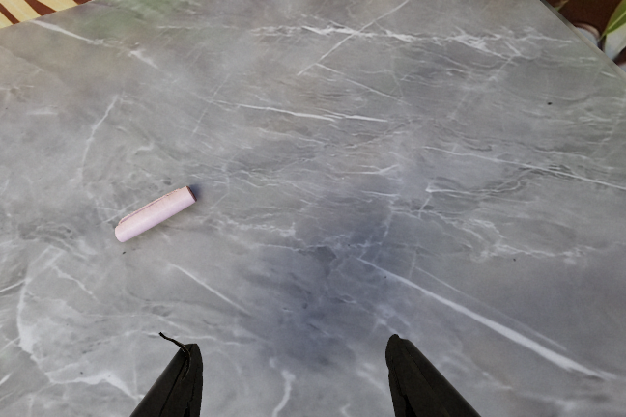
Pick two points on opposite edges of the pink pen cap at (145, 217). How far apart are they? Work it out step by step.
Physical span ≈ 5.9 cm
Edges: (116, 234), (192, 192)
Apparent span = √((192 - 116)² + (234 - 192)²) = 87 px
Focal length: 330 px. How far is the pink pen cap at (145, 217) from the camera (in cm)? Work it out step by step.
Depth = focal length · physical span / apparent span = 330 · 5.9 / 87 = 22.4 cm
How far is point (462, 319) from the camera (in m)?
0.189
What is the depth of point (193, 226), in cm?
23.9
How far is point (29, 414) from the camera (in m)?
0.199
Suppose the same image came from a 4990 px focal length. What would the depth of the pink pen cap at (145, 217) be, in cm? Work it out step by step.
Depth = focal length · physical span / apparent span = 4990 · 5.9 / 87 = 338.4 cm
